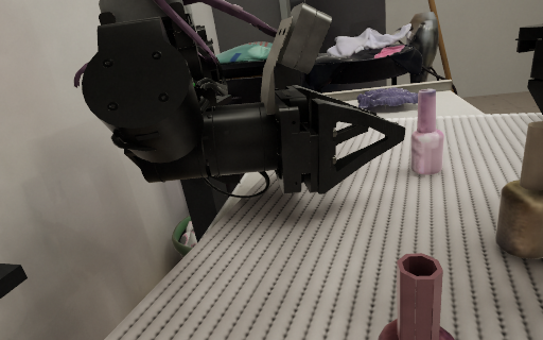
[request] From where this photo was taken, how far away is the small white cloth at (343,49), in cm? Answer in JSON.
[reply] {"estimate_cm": 120.7}
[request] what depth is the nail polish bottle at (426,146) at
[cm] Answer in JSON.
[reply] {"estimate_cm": 28.9}
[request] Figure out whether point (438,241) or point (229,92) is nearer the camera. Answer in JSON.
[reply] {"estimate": "point (438,241)"}
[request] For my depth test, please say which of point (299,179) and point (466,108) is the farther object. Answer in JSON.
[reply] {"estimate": "point (466,108)"}
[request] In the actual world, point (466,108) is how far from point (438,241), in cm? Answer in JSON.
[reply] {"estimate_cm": 35.2}
